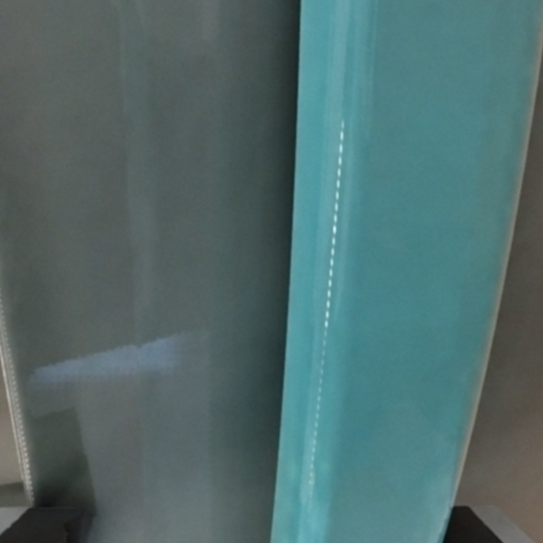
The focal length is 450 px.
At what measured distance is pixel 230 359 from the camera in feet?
0.258

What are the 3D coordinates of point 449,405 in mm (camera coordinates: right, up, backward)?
(19, -14, -48)

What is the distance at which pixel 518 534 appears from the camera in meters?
0.069

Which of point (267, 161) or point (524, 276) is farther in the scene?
point (524, 276)

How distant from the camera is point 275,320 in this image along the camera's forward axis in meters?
0.078

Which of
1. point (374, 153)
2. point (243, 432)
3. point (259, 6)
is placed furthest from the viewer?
point (243, 432)

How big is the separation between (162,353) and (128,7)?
0.050 meters

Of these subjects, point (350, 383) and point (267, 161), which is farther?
point (267, 161)

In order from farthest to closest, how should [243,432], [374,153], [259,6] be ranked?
[243,432], [259,6], [374,153]

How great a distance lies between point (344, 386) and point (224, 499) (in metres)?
0.060

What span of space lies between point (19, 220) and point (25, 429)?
0.035 m

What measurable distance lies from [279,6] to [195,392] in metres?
0.062

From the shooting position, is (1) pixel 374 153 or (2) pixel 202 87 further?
(2) pixel 202 87

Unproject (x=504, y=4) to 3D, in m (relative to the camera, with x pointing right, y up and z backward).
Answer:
(0.020, 0.023, -0.038)

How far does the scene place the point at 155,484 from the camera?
0.275ft

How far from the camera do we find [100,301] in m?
0.068

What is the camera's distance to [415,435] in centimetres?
4.9

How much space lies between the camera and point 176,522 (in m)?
0.089

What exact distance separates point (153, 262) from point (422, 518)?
50 mm

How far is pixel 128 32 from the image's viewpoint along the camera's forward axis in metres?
0.057

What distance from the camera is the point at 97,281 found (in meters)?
0.067

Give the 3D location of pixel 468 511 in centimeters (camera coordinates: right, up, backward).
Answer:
(3.3, -4.1, -7.6)

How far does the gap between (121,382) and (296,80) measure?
2.17 inches
